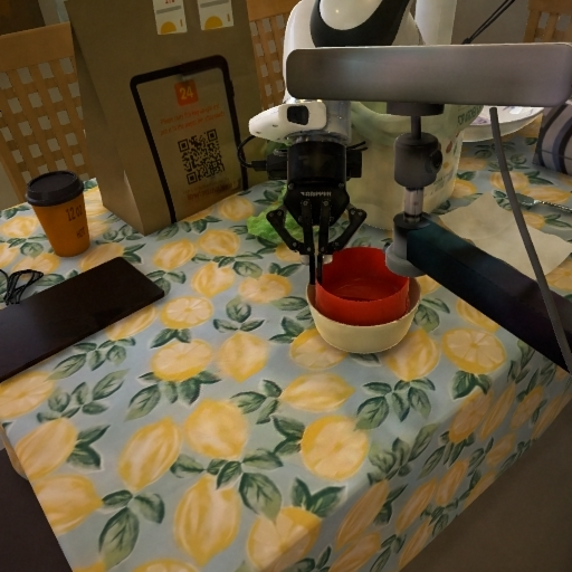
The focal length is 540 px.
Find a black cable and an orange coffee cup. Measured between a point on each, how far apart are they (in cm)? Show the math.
Black cable: pixel (24, 287), depth: about 85.1 cm
Orange coffee cup: pixel (72, 237), depth: about 90.5 cm
Offset in the image plane: about 9.9 cm
Depth offset = 90.5 - 85.1 = 5.4 cm
Total distance = sqrt(offset in the image plane^2 + depth offset^2) = sqrt(9.9^2 + 5.4^2) = 11.3 cm
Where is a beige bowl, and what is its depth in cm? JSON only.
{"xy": [365, 339], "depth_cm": 65.7}
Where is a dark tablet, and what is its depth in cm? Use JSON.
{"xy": [51, 323], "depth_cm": 77.6}
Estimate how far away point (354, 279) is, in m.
0.76
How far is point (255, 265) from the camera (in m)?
0.87
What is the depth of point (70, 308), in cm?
80.0
